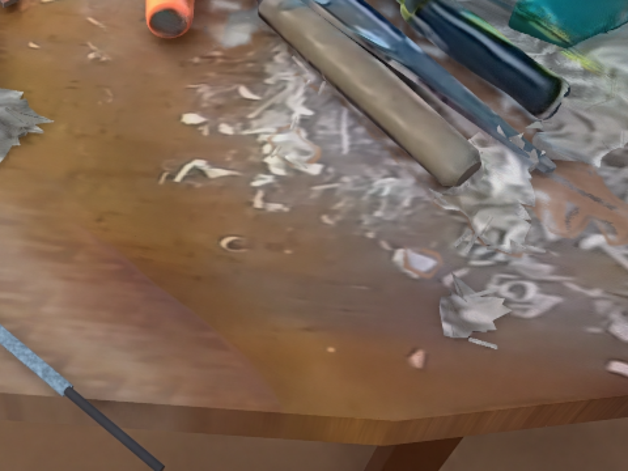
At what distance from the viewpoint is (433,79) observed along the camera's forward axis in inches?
21.33

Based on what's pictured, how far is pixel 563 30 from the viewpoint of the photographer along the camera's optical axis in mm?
560

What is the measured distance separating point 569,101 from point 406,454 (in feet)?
1.498

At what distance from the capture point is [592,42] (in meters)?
0.553

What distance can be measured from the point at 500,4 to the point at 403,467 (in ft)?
1.626

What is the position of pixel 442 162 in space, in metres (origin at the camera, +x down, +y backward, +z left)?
(-0.037, -0.495, -0.065)

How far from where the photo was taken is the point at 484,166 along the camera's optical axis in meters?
0.509

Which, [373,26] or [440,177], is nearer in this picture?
[440,177]

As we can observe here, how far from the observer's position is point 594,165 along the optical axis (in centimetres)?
53.4

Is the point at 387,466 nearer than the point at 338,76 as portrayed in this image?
No

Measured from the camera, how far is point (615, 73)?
548 mm

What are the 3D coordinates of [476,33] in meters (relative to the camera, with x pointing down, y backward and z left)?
(-0.112, -0.541, -0.090)

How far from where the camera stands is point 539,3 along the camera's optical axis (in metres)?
0.563

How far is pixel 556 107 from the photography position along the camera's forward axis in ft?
1.740

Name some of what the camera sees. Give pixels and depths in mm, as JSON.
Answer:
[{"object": "small blue-grey hand file", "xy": [47, 372], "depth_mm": 425}]

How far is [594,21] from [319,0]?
0.157 meters

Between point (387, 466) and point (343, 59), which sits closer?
point (343, 59)

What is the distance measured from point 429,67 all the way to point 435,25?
0.085 ft
